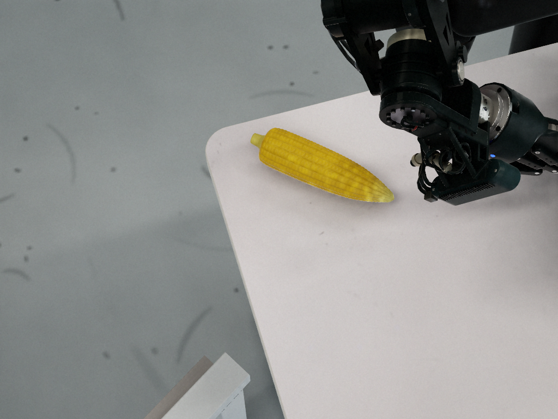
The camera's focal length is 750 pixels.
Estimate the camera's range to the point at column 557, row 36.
roughly 126.4 centimeters
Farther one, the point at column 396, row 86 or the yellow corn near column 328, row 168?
the yellow corn near column 328, row 168
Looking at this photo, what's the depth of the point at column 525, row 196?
roughly 97.3 centimeters
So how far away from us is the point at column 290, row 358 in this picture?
roughly 88.4 centimeters
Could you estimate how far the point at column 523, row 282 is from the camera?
roughly 92.7 centimeters
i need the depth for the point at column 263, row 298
roughly 91.1 centimeters
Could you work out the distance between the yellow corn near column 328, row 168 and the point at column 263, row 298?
roughly 17.8 centimeters
